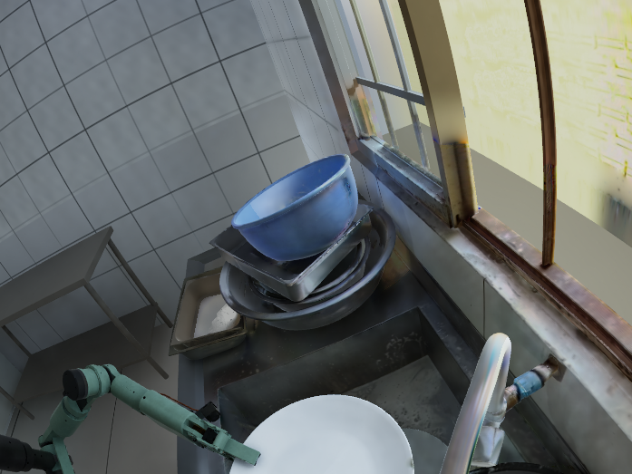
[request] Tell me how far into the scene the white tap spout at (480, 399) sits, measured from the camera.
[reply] 0.203 metres
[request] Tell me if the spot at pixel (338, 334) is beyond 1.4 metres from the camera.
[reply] no
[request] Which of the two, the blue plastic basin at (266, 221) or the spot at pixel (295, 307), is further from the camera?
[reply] the spot at pixel (295, 307)
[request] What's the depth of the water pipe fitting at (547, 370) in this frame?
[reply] 0.373 metres
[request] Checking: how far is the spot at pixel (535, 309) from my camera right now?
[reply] 0.434 metres
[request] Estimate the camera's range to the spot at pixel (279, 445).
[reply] 0.499 metres
